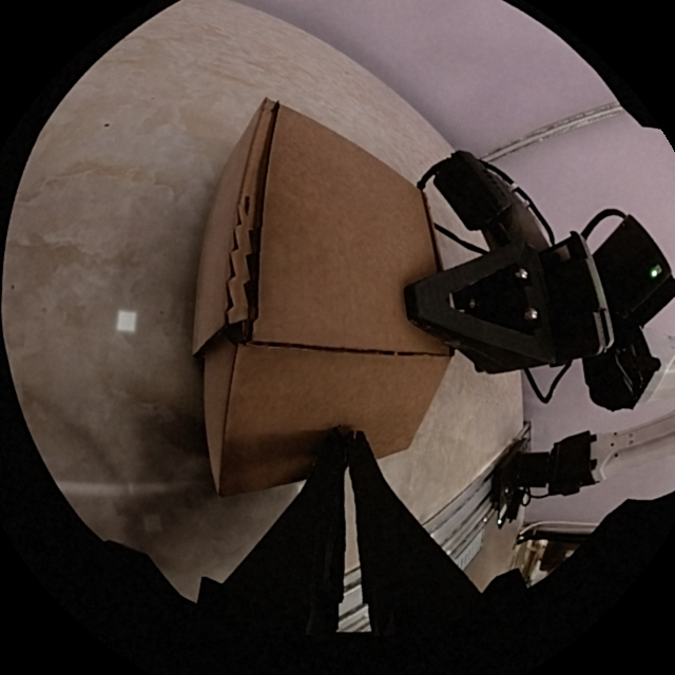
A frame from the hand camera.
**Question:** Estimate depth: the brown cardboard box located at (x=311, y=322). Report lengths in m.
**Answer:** Around 0.07 m.

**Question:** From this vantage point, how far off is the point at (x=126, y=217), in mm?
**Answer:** Around 88 mm.

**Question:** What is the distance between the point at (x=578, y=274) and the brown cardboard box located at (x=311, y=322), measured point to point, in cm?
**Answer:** Around 13 cm.

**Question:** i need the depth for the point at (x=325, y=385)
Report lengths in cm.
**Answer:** Around 8 cm.

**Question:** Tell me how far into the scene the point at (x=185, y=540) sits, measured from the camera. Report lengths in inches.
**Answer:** Around 3 in.

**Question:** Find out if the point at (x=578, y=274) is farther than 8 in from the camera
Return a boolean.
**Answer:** False

